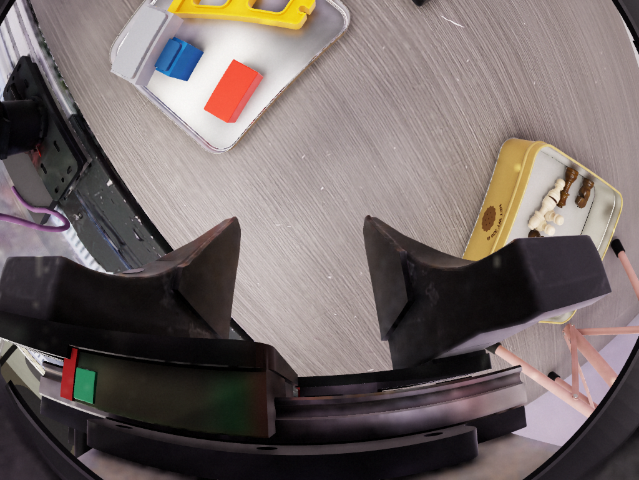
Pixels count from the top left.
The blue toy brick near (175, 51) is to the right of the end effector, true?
no
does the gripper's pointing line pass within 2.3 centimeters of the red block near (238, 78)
no
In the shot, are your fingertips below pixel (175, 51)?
Yes.
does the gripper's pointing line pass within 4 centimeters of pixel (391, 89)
no
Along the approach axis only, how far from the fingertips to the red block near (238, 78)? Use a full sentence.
The fingertips would come level with the red block near (238, 78) after a forward move of 13.7 centimeters.
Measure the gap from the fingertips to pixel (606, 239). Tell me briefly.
The separation between the fingertips and pixel (606, 239) measures 37.7 centimeters.
